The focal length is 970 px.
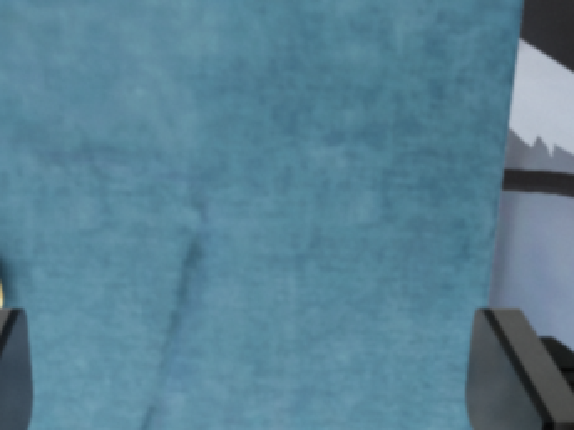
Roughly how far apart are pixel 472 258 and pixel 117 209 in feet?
0.58

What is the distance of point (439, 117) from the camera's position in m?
0.46

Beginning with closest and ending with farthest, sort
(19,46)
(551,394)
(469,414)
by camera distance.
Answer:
(551,394), (469,414), (19,46)

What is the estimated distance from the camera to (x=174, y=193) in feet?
1.53

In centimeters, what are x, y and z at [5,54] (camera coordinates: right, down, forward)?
(-12.8, -7.4, 43.6)

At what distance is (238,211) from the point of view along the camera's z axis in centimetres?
47.2

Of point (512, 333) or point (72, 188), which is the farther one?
point (72, 188)

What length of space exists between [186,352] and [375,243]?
0.11 m

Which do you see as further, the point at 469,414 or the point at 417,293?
the point at 417,293

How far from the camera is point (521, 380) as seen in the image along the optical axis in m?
0.14

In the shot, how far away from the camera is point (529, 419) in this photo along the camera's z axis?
0.14m

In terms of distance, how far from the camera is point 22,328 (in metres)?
0.16

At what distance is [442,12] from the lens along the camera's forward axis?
1.460 feet

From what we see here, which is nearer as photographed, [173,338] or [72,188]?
[72,188]

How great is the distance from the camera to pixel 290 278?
487 millimetres

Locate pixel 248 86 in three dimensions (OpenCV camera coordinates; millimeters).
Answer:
(-18, -60, 450)

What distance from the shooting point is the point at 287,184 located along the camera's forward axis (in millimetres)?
469

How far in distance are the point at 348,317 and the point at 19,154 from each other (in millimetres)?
184

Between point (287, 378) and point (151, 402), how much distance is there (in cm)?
7.3

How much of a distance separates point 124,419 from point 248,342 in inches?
3.15

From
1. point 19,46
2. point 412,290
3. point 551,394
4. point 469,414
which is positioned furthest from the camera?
point 412,290

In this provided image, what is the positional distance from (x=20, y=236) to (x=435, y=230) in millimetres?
205

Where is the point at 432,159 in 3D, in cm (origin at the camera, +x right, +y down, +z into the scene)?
(7.0, -2.6, 47.0)
